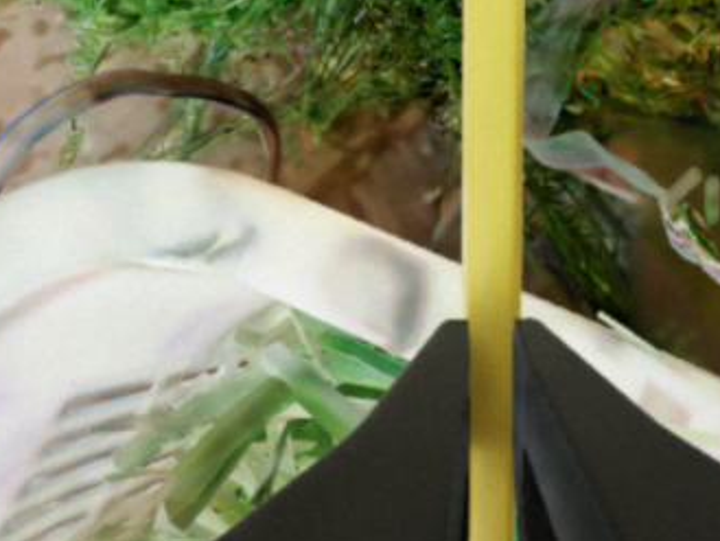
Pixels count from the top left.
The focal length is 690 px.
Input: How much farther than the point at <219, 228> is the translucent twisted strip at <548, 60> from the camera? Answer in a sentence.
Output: Measured from the camera, the translucent twisted strip at <548, 60> sits behind the point at <219, 228> by 0.314 m.
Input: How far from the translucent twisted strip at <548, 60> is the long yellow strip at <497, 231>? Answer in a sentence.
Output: The long yellow strip at <497, 231> and the translucent twisted strip at <548, 60> sit about 0.412 m from each other.
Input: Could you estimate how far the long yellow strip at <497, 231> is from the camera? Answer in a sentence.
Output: From the look of it, the long yellow strip at <497, 231> is 0.080 m from the camera.
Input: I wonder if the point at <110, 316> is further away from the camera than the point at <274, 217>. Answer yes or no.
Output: yes
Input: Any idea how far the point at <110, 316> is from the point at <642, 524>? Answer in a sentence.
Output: The point at <110, 316> and the point at <642, 524> sit about 0.172 m from each other.
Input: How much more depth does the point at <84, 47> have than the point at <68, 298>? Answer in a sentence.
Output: The additional distance from the camera to the point at <84, 47>, beyond the point at <68, 298>, is 0.386 m.
